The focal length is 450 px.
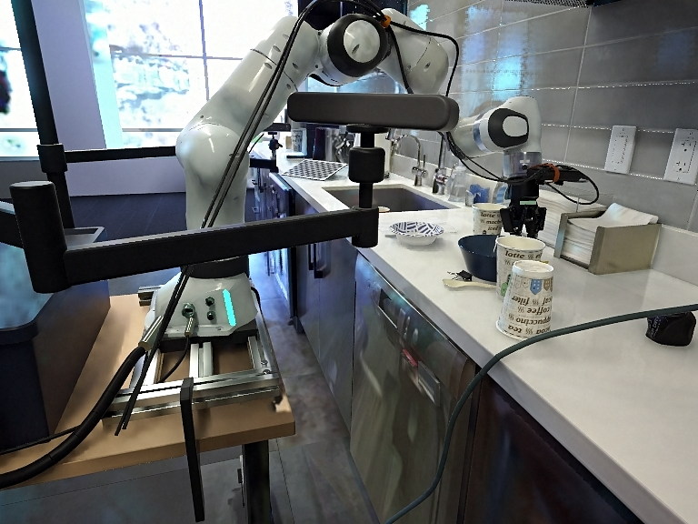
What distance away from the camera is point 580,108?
1.238m

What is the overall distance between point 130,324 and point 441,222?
93.0 cm

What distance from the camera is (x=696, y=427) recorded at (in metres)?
0.532

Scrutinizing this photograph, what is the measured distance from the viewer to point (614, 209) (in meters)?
1.103

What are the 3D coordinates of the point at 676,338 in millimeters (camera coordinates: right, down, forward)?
(517, 121, 707)

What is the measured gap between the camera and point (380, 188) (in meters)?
2.145

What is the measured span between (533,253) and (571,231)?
1.177 feet

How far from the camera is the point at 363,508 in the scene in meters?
1.429

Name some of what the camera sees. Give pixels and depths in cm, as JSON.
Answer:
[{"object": "cabinet door", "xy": [309, 307], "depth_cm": 215.4}, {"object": "napkin holder", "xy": [633, 246], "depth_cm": 101.2}, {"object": "cord", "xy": [571, 329], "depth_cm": 63.1}]

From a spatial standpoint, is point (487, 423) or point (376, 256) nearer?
point (487, 423)

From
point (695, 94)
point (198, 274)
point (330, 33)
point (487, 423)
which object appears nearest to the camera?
point (487, 423)

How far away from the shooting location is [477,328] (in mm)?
759

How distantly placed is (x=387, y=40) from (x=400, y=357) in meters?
0.668

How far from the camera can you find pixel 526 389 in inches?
24.05

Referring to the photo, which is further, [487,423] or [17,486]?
[487,423]

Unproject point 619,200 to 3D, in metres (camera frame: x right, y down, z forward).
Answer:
(0.689, -0.156, 1.141)

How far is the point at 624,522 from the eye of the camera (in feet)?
1.631

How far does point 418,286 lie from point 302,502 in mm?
938
